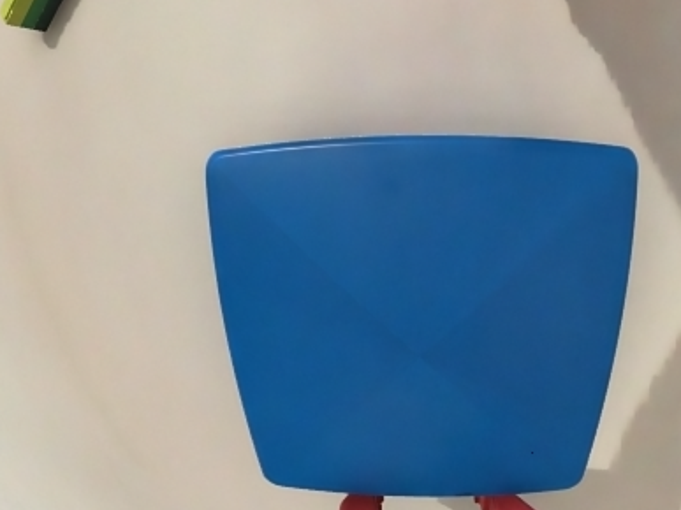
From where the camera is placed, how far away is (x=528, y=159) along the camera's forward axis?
0.076 m

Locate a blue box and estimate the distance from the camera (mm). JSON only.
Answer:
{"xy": [368, 268], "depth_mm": 90}

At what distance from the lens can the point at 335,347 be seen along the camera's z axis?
0.317 feet

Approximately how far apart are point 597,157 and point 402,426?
8.5 centimetres

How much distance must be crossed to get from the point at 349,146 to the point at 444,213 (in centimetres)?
2.6

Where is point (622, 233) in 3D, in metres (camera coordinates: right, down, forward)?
(0.065, -0.006, 0.074)

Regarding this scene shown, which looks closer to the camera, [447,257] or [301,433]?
[447,257]

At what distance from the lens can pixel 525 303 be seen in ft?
0.273

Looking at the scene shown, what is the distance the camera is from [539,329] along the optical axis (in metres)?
0.084

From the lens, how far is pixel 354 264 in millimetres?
91

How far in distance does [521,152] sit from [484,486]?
9.6 centimetres

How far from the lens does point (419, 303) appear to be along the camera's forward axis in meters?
0.089

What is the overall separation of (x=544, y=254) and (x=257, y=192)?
69 mm

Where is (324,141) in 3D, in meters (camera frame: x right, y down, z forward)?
(-0.004, -0.026, 0.086)

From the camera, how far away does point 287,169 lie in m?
0.089

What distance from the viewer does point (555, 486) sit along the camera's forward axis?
0.305ft

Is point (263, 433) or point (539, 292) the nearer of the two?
point (539, 292)

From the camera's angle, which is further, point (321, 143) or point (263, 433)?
point (263, 433)
